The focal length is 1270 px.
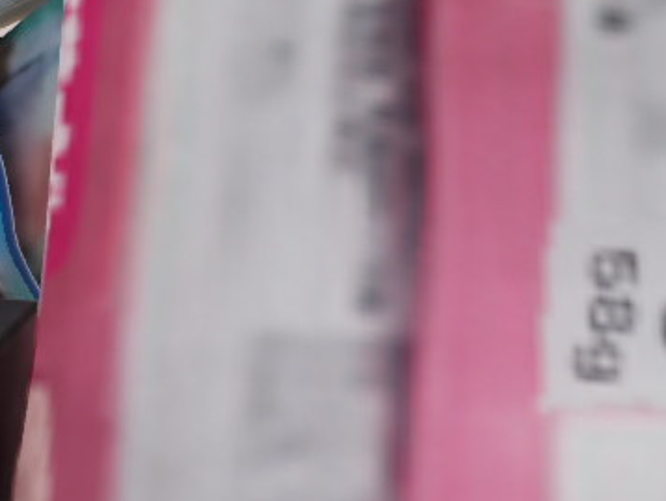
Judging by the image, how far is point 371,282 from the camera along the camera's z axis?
0.10 m

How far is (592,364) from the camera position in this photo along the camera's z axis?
10.1cm

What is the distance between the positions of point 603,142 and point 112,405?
0.04m

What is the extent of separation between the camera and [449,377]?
0.326 feet

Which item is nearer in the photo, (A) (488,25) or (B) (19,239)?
(A) (488,25)

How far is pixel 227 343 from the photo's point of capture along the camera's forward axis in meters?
0.10

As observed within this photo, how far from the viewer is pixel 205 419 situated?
0.10m

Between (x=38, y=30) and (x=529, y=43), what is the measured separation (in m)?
0.10

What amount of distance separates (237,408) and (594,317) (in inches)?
1.15

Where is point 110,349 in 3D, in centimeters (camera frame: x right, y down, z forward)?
(-1.7, 0.7, 9.7)

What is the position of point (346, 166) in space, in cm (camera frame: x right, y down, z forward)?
(0.1, -0.7, 10.3)

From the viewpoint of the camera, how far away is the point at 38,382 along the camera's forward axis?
0.10 meters

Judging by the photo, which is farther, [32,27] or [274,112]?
[32,27]

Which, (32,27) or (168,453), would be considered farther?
(32,27)

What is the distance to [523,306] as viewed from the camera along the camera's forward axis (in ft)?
0.33

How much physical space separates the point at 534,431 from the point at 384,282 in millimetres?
17

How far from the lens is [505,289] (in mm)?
101

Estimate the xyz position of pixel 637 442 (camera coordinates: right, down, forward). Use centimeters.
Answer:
(2.4, 1.5, 9.9)

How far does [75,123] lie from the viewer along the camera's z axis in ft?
0.33
